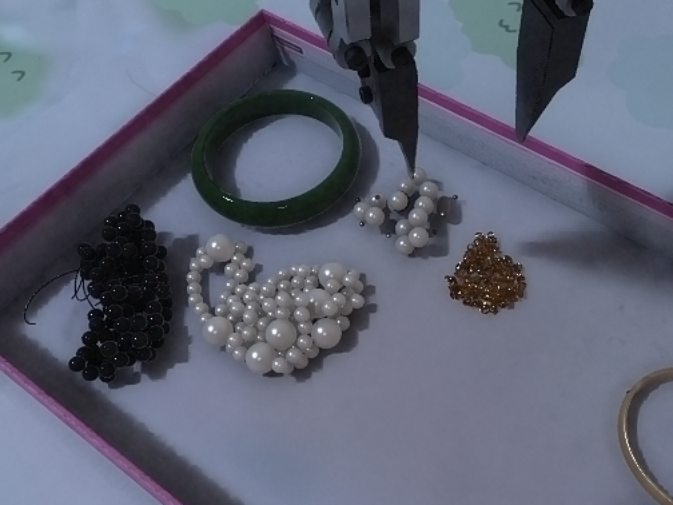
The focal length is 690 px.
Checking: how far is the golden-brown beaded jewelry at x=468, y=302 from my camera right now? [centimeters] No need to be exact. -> ~27 cm.
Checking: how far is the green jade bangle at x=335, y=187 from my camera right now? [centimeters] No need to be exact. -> ~30 cm.
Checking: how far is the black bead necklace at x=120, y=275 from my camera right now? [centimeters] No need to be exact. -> ~29 cm.
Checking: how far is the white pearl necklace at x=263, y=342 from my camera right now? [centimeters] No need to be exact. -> ~27 cm.
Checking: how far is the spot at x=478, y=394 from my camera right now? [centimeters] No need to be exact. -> ~25 cm.
